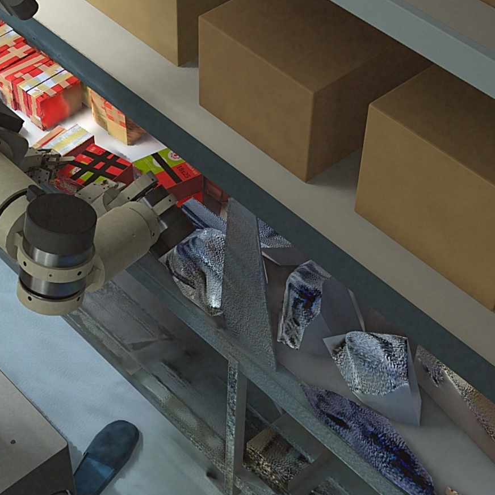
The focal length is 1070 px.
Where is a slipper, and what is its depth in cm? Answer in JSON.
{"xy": [97, 460], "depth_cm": 266.8}
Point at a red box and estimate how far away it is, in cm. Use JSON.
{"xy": [66, 92], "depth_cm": 265.9}
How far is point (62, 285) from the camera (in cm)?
164.2
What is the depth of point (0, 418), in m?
2.416
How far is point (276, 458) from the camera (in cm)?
250.0
